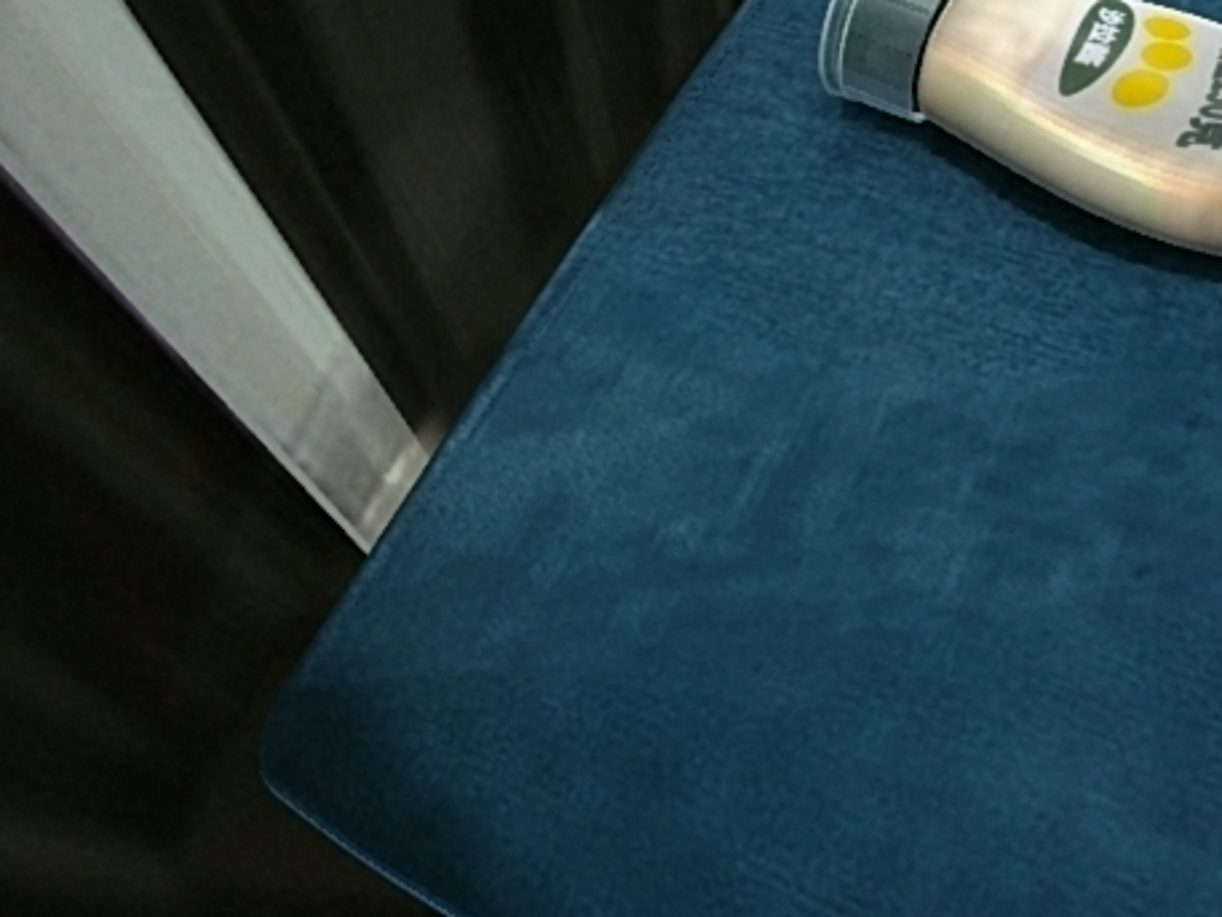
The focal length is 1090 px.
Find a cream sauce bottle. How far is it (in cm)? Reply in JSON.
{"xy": [1153, 151], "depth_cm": 28.4}
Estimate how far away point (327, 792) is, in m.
0.270
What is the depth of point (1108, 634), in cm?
26.4
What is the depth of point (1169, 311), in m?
0.307
